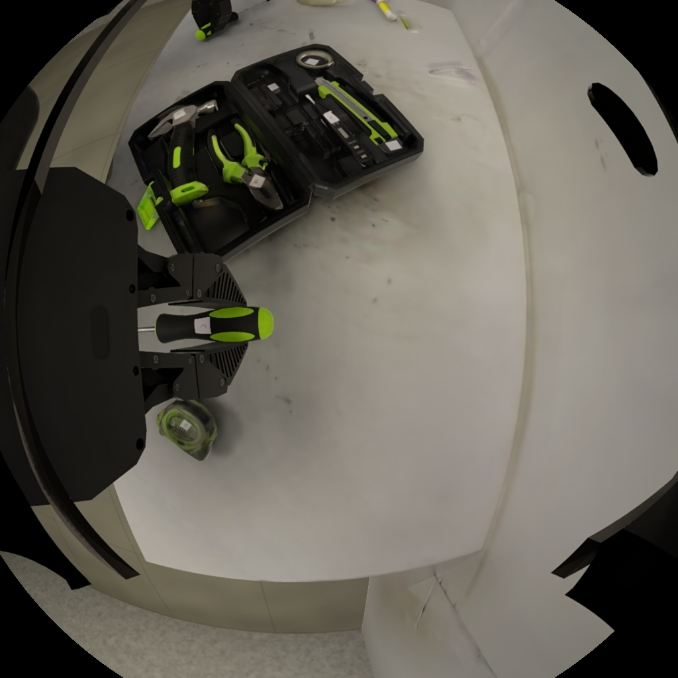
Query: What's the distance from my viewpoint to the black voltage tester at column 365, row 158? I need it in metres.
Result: It's about 0.259 metres away.
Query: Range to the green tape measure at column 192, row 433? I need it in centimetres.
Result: About 25.2 centimetres from the camera.
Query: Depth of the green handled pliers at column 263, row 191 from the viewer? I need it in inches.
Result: Approximately 9.9 inches.
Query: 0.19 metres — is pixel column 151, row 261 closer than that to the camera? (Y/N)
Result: Y
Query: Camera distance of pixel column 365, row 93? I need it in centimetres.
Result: Roughly 24.9 centimetres.
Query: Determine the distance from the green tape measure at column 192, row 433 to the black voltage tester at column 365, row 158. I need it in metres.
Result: Somewhere around 0.350 metres.
